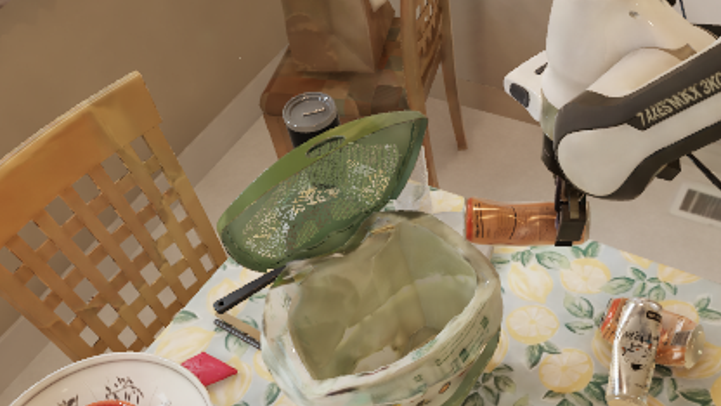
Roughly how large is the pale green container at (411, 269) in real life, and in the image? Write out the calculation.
True size ≈ 30.3 cm
Edges: (274, 381), (483, 253)
Size in pixels = √((483 − 274)² + (381 − 253)²) = 245 px
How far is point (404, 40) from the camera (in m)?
1.871
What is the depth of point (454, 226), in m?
1.309
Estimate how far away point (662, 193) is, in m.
2.378
